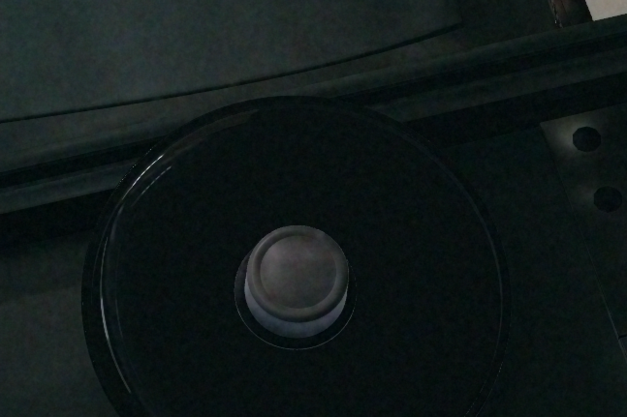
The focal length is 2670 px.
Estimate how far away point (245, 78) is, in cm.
78.7
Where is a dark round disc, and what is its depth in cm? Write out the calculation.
Pixel: (291, 340)
Endpoints: (81, 302), (511, 302)
Apparent span = 511 - 81 = 430 px
Physical span: about 11.8 cm
Depth = focal length * physical span / apparent span = 2670 * 11.8 / 430 = 73.3 cm
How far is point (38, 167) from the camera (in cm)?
75.0
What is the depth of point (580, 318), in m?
0.750
